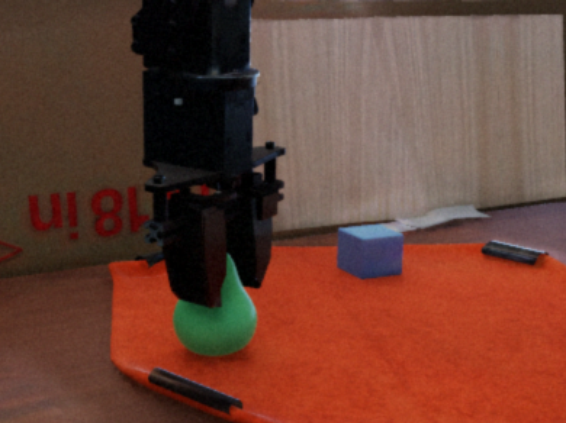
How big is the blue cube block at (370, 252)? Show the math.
Actual size ≈ 4.2 cm
Edge pixels: (337, 252), (403, 252)
Apparent size = 403 - 337 = 66 px
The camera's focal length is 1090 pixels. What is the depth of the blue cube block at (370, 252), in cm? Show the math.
Distance from the camera = focal length × actual size / apparent size = 1090 × 4.2 / 66 = 69.4 cm
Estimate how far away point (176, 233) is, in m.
0.484
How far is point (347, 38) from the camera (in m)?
0.775
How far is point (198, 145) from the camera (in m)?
0.496
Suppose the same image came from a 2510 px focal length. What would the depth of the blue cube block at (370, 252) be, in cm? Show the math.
Distance from the camera = focal length × actual size / apparent size = 2510 × 4.2 / 66 = 159.7 cm
